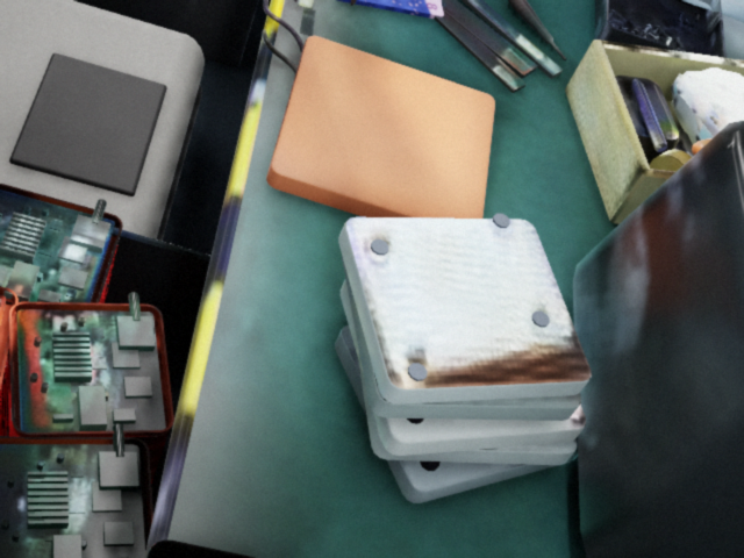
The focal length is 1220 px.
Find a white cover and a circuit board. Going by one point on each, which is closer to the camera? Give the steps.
White cover: at (426, 316), depth ≈ 64.6 cm
Circuit board: at (115, 384), depth ≈ 101.2 cm
Compare the depths: 64.6 < 101.2
Closer: white cover
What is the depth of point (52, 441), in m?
0.965
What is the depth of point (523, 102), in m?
0.914
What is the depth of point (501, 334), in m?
0.655
